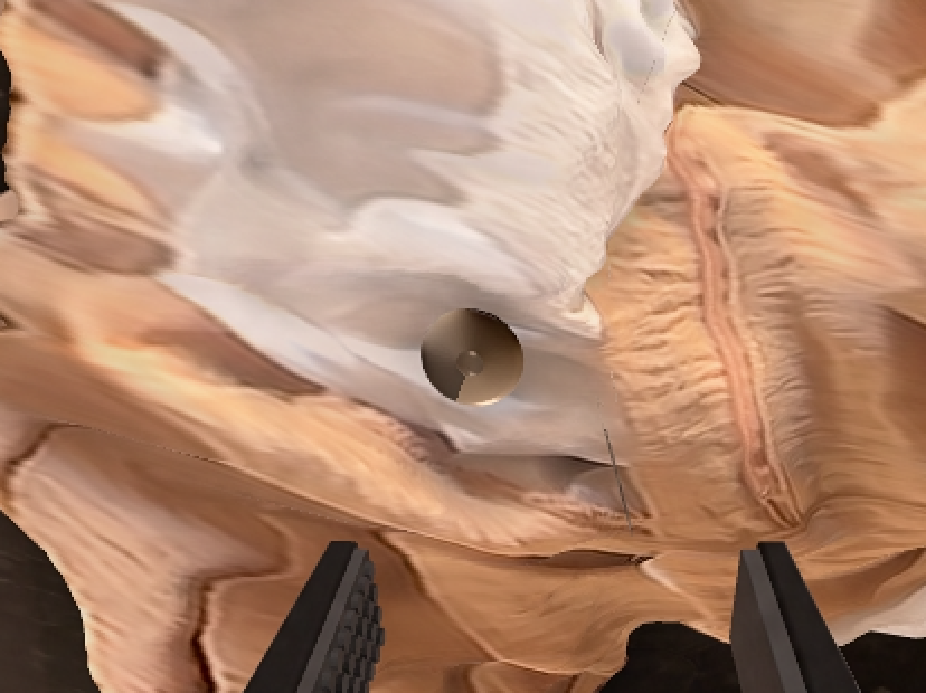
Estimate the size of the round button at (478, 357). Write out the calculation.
True size ≈ 2.2 cm
Edge pixels: (420, 357), (522, 357)
Size in the image = 522 - 420 = 102 px
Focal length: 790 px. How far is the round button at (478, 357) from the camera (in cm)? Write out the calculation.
Distance = focal length × true size / size in the image = 790 × 2.2 / 102 = 17.0 cm
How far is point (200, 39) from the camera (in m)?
0.171
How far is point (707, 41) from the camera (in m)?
0.188
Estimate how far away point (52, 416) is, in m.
0.235
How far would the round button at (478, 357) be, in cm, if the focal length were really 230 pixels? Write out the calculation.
Distance = focal length × true size / size in the image = 230 × 2.2 / 102 = 5.0 cm
